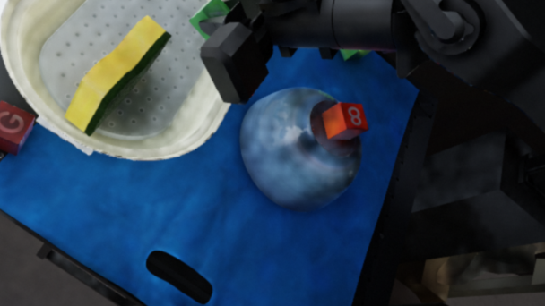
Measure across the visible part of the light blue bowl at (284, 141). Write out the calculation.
Real size ≈ 13.6 cm
Edges: (266, 95), (333, 200)
Size in the image = √((333 - 266)² + (200 - 95)²) = 125 px
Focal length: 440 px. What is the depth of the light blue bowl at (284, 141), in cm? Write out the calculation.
Depth = focal length · real size / size in the image = 440 · 13.6 / 125 = 47.9 cm
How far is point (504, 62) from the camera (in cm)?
26.5
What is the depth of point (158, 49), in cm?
39.4
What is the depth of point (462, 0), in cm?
26.2
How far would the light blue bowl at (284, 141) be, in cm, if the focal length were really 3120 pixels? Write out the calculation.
Depth = focal length · real size / size in the image = 3120 · 13.6 / 125 = 339.5 cm
